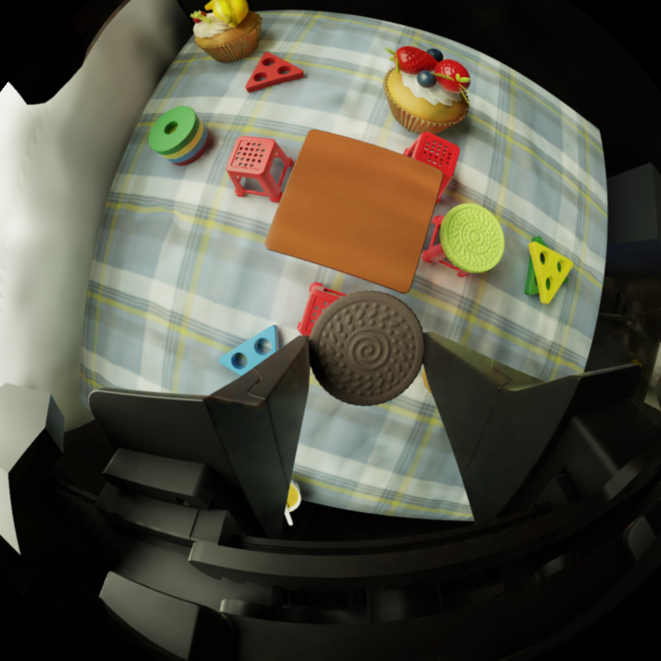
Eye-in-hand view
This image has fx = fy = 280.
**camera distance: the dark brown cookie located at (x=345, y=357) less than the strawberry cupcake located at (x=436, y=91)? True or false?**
True

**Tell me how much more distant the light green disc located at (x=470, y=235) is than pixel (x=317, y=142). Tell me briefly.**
by 2.7 cm

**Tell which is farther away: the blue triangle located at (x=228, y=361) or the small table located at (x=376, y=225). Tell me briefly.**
The blue triangle is further away.

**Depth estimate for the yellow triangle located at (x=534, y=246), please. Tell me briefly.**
17.7 cm from the camera.

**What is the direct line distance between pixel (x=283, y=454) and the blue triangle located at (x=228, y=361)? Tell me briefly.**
I'd say 14.5 cm.

